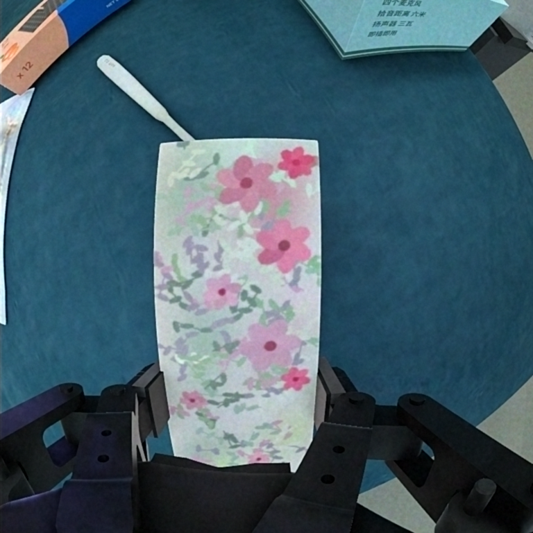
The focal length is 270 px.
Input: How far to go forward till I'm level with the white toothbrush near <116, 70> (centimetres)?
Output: 6.2 centimetres.
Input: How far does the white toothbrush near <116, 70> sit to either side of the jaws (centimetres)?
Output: 12.2 centimetres to the left.
